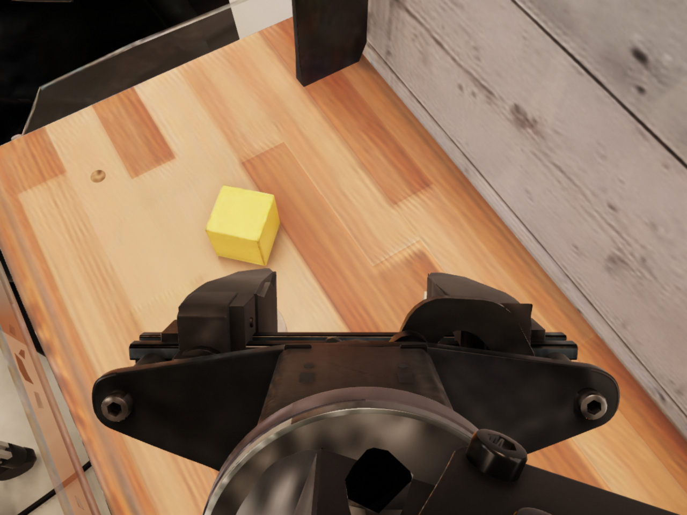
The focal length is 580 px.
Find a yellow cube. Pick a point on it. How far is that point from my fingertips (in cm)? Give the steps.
Where the fingertips would meet: pixel (351, 306), depth ~ 17.7 cm
Yellow cube: pixel (254, 228), depth ~ 29.5 cm
Ahead = object depth - fingertip depth = 29.5 - 17.7 = 11.8 cm
Right of the fingertips ~ -4.7 cm
Down from the fingertips ~ -2.9 cm
Distance = sqrt(ahead**2 + right**2 + down**2) = sqrt(11.8**2 + (-4.7)**2 + (-2.9)**2) = 13.0 cm
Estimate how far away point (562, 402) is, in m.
0.113
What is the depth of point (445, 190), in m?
0.339
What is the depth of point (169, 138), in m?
0.356
